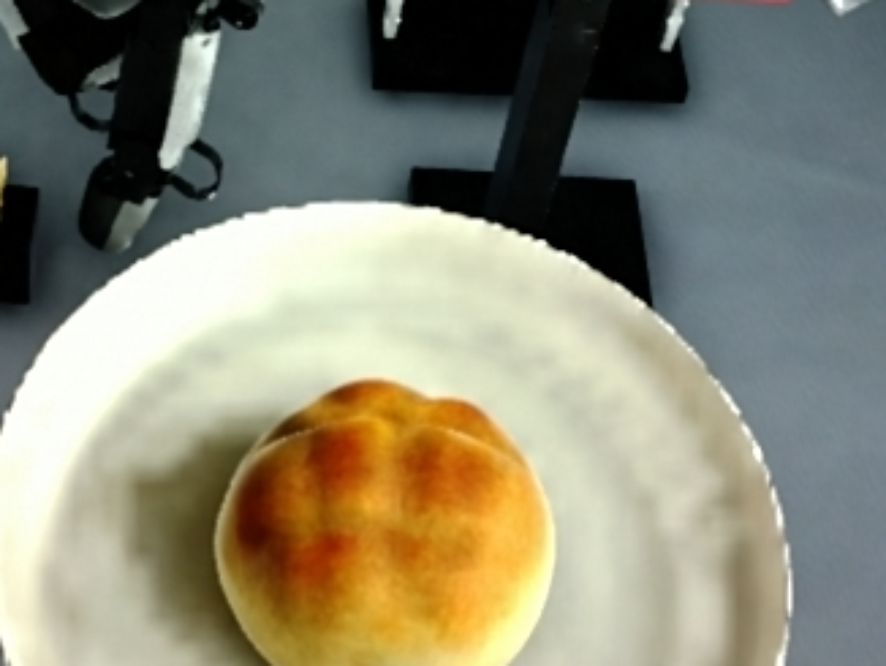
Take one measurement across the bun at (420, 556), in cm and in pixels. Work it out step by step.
Real span ≈ 7.9 cm
Edge pixels: (223, 503), (546, 590)
Span in pixels = sqrt((546 - 223)^2 + (590 - 503)^2) = 335 px
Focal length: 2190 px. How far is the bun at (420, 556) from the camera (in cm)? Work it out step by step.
Distance = focal length * real span / span in pixels = 2190 * 7.9 / 335 = 51.6 cm
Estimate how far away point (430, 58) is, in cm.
76.9
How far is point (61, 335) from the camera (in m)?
0.55
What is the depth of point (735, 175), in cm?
76.1
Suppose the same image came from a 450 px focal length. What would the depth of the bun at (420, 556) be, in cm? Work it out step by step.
Distance = focal length * real span / span in pixels = 450 * 7.9 / 335 = 10.6 cm
